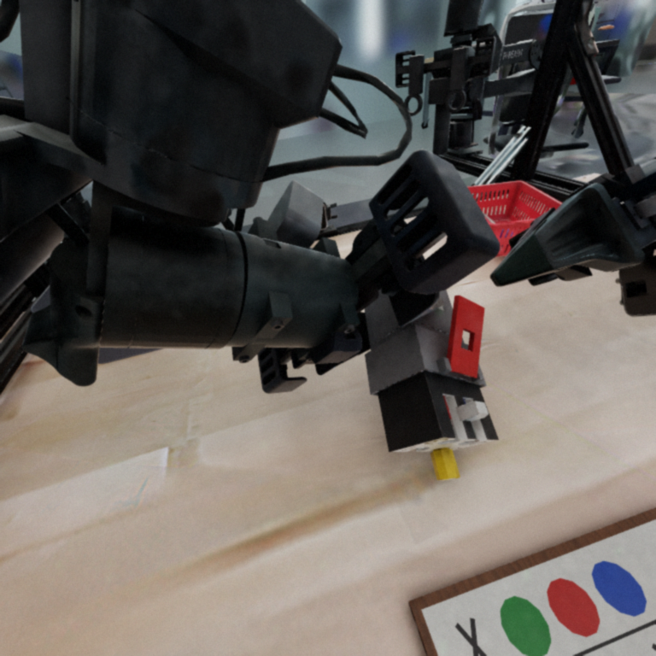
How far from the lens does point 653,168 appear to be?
20.5 cm

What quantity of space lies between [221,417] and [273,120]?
249 mm

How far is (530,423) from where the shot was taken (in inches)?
9.50

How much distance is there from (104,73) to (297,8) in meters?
0.049

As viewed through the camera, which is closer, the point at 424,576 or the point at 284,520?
the point at 424,576

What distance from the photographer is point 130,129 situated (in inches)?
3.04

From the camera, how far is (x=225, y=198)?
0.096 m

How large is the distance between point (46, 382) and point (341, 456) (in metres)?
0.342

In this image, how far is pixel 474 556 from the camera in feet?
0.598

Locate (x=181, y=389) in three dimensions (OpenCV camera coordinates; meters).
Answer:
(-0.149, 0.062, 0.310)

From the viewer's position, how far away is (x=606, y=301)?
0.338 m

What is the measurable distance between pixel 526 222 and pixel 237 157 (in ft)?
1.351

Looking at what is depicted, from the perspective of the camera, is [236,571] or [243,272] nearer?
[243,272]

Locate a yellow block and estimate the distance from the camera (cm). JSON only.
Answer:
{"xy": [447, 462], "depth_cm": 18.8}

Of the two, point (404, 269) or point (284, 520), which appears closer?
point (404, 269)

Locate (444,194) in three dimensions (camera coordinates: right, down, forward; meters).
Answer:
(0.046, -0.052, 0.120)

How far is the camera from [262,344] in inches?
5.91

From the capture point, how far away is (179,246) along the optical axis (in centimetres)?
11.1
